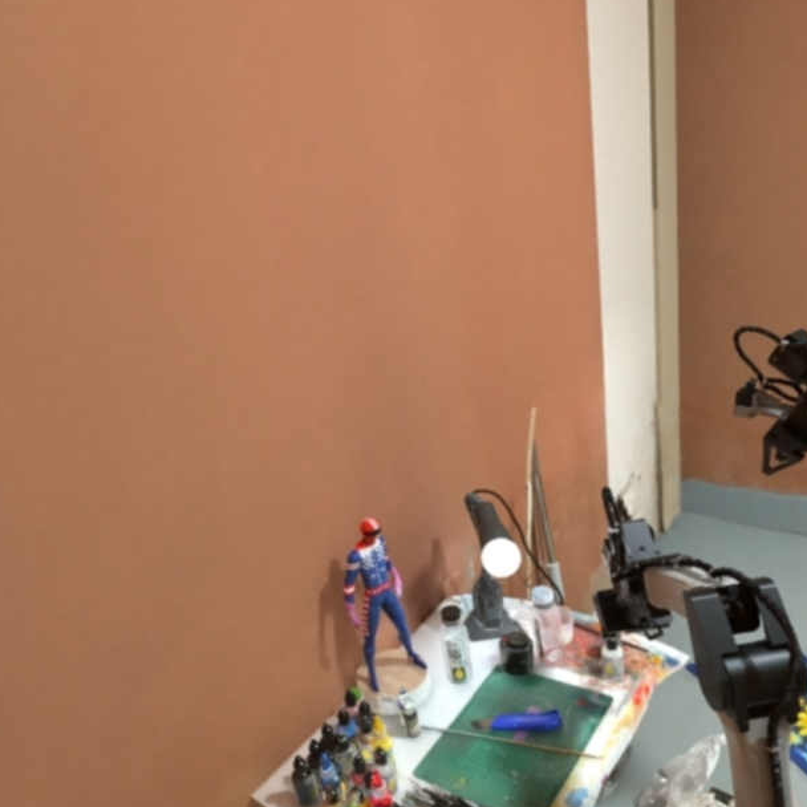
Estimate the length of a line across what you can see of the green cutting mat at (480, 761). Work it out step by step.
Actual span ≈ 21.8 cm
Endpoints: (434, 744), (560, 791)
Span in pixels = √((560 - 434)² + (791 - 744)²) = 134 px
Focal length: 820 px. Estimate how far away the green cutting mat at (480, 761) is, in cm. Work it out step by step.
Depth = focal length · actual span / span in pixels = 820 · 21.8 / 134 = 133.4 cm
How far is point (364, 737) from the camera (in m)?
1.319
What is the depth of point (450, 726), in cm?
138.6
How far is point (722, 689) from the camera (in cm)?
82.6
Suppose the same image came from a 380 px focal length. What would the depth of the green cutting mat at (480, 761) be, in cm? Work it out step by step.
Depth = focal length · actual span / span in pixels = 380 · 21.8 / 134 = 61.8 cm
